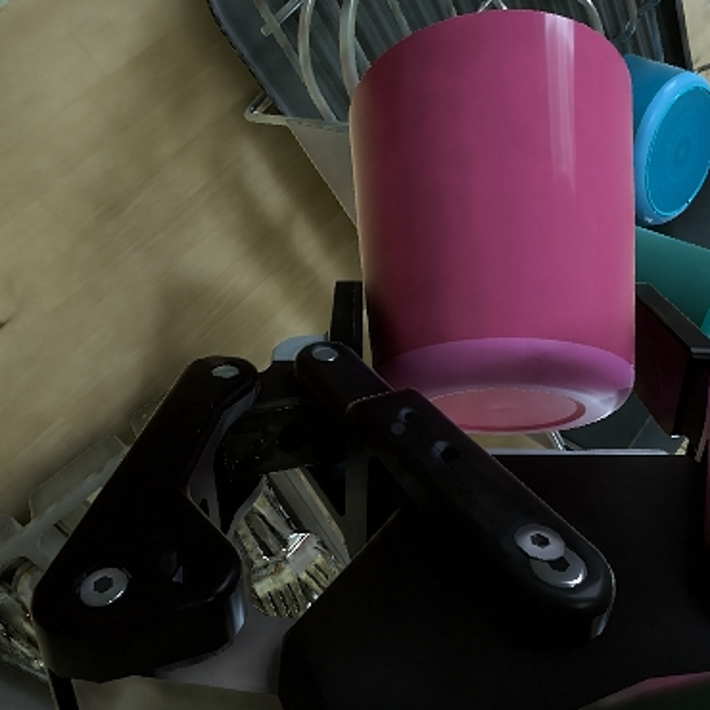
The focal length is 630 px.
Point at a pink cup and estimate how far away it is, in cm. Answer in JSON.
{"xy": [547, 135], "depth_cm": 13.4}
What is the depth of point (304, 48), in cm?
24.4
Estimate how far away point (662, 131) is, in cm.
38.6
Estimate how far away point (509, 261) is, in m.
0.125
